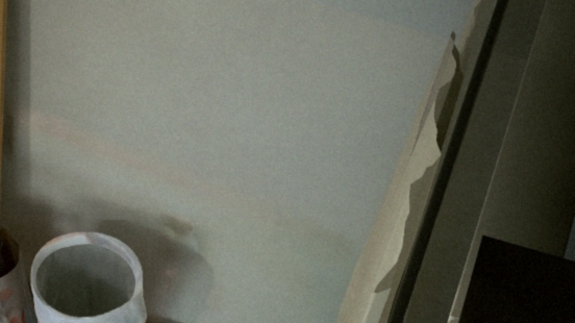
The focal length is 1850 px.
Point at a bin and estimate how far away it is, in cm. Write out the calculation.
Pixel: (96, 277)
Endpoints: (37, 321), (145, 308)
Size in pixels = sqrt((145 - 37)^2 + (321 - 308)^2) = 109 px
True size ≈ 22.8 cm
Distance = focal length * true size / size in pixels = 1850 * 22.8 / 109 = 387.0 cm
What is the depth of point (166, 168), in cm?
383.1
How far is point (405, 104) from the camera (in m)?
3.514
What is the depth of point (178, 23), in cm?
354.5
